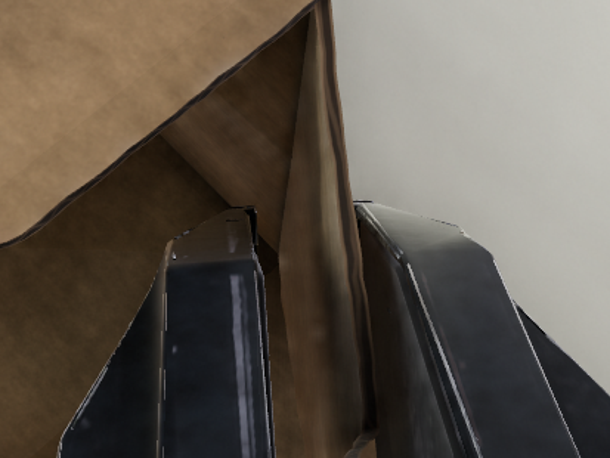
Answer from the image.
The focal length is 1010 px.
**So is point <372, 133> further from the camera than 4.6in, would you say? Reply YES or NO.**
YES

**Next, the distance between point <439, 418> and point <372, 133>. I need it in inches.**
The distance is about 3.8in.

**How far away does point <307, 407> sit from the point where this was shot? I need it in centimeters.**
12.5cm.

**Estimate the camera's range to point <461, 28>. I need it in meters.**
The camera is 0.170m from point <461, 28>.

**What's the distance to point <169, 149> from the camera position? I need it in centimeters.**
15.7cm or so.

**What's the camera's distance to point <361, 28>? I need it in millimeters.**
Roughly 170mm.

